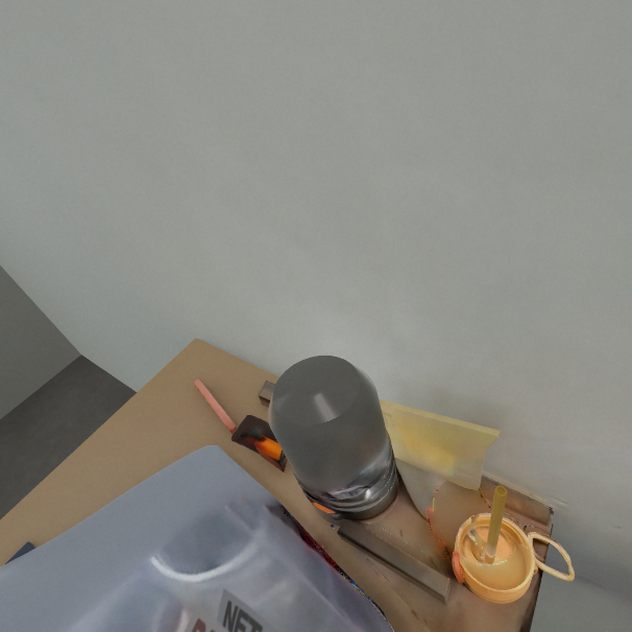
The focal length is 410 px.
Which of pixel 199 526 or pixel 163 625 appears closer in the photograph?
pixel 163 625

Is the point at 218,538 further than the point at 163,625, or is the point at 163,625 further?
the point at 218,538

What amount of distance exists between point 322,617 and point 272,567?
0.069 m

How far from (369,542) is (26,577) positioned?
371mm

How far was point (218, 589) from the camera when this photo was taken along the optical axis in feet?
1.272

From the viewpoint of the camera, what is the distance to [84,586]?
1.355 feet

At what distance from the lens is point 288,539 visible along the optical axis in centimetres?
39.0

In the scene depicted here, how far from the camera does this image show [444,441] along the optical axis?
41.0 centimetres

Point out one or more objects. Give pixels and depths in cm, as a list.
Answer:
- dark grey rounded cylinder [338,447]: 35.7 cm
- pale yellow sheet [443,439]: 40.8 cm
- orange plastic cup [493,568]: 38.6 cm
- grey-brown metal bar [392,558]: 40.8 cm

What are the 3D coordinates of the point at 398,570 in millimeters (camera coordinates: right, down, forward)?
(82, 258, 400)

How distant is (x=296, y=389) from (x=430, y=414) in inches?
5.21

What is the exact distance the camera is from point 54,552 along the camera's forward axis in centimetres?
45.9

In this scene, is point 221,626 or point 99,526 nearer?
point 221,626

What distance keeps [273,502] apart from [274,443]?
9.0cm

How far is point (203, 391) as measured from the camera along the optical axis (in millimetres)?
629

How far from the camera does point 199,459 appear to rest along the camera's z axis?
508mm

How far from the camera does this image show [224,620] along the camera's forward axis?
1.198 ft

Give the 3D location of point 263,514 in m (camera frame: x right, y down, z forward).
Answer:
(-0.054, 0.213, 0.421)
